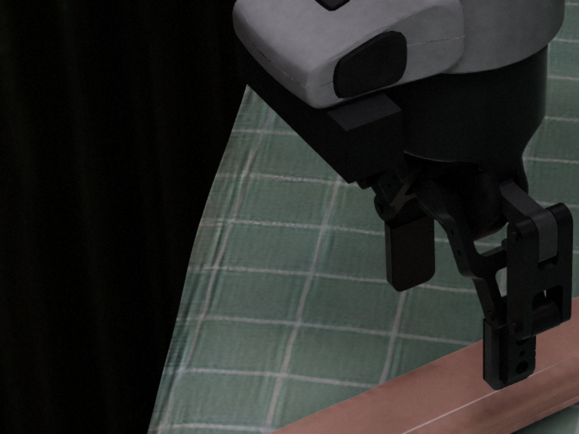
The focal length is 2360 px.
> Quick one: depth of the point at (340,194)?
123.4cm
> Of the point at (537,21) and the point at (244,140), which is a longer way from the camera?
The point at (244,140)
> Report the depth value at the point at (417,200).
105.6cm
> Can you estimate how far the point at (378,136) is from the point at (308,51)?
4.3cm
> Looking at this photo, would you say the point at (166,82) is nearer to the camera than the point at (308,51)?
No
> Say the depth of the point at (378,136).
90.4cm
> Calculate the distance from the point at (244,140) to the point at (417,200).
23.6cm
